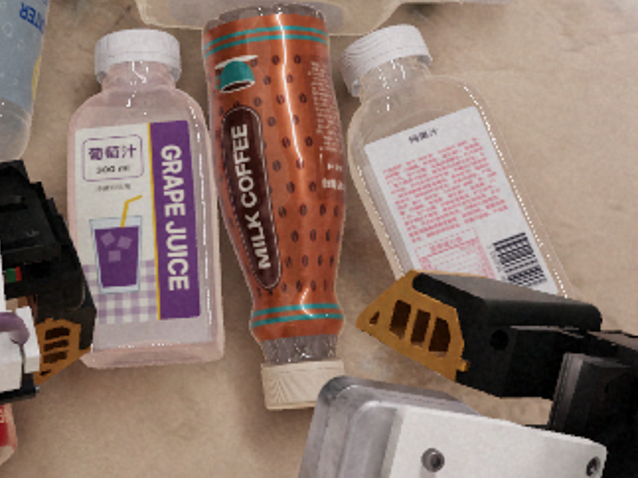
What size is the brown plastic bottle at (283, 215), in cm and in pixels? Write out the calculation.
Actual size ≈ 16.0 cm
Edges: (263, 5), (299, 371)
Size in the image = √((299 - 263)² + (371 - 5)²) = 368 px
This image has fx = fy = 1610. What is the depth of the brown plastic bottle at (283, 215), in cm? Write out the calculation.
Depth = focal length · actual size / size in the image = 1610 · 16.0 / 368 = 70.0 cm
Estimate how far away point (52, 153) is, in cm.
77.7
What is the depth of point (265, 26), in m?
0.713
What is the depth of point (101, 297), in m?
0.707
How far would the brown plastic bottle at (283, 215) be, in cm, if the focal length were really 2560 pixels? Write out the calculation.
Depth = focal length · actual size / size in the image = 2560 · 16.0 / 368 = 111.3 cm
